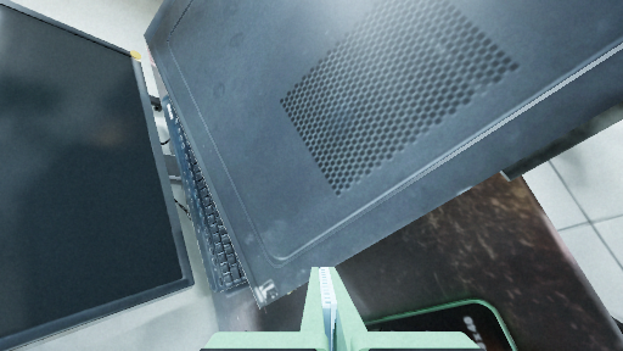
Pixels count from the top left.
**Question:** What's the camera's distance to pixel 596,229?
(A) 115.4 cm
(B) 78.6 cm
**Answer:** (B)

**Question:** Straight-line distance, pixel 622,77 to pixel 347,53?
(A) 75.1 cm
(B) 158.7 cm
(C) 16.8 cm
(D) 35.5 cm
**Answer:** (C)

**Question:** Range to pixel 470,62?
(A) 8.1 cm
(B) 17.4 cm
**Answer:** (B)

